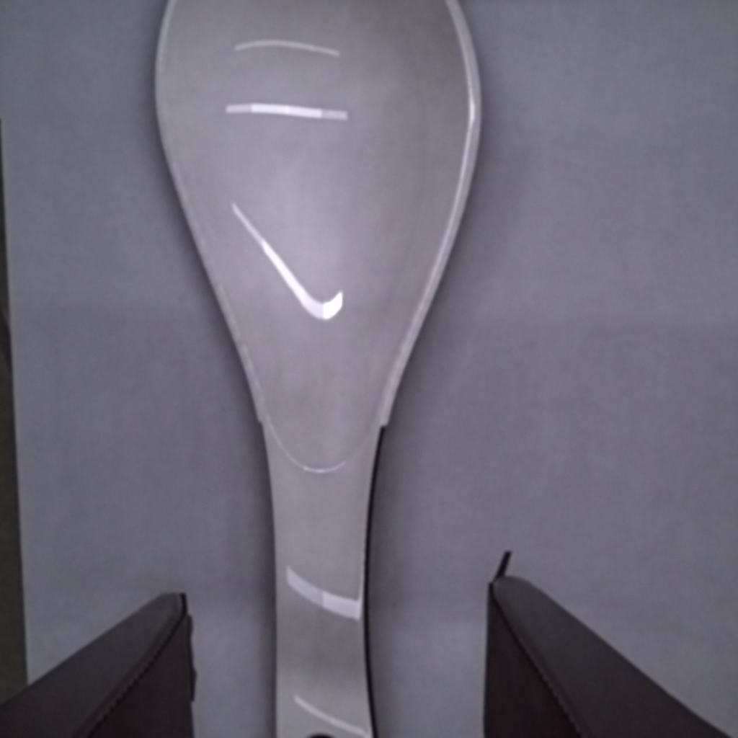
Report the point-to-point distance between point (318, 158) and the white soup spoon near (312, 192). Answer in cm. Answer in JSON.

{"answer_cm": 0.5}

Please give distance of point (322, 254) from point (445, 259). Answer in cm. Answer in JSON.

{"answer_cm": 2.0}

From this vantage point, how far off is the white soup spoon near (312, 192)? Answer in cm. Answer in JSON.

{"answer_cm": 12.2}

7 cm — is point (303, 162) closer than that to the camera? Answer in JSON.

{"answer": false}

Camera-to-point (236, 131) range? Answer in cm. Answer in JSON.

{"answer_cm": 11.8}

